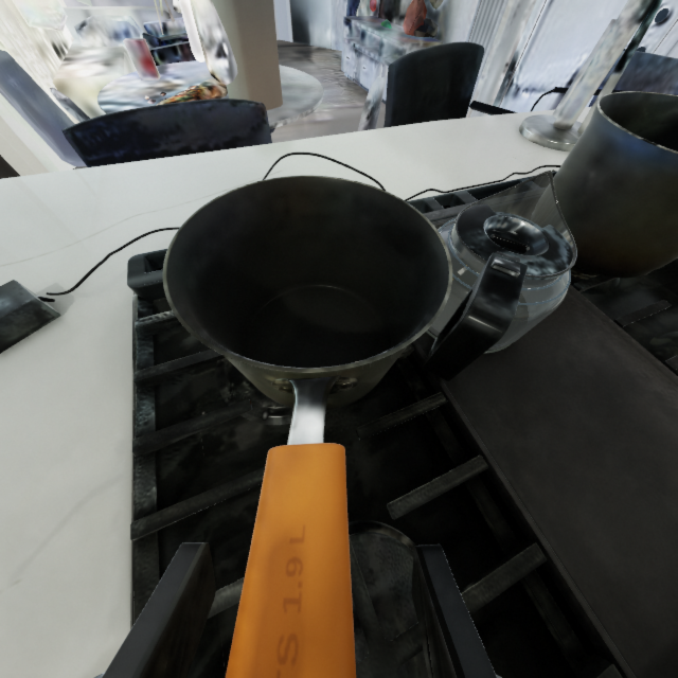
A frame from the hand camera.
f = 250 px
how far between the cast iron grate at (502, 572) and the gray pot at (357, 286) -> The distance is about 25.1 cm.
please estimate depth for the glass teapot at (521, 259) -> 18.6 cm from the camera.
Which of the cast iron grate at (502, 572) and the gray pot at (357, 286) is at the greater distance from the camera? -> The gray pot lies farther out.
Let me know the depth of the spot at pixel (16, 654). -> Approximately 15.7 cm.
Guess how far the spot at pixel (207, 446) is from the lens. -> It's 24.2 cm away.
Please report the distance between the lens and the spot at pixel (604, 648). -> The spot at pixel (604, 648) sits about 15.1 cm away.
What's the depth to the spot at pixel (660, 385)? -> I'd estimate 24.4 cm.
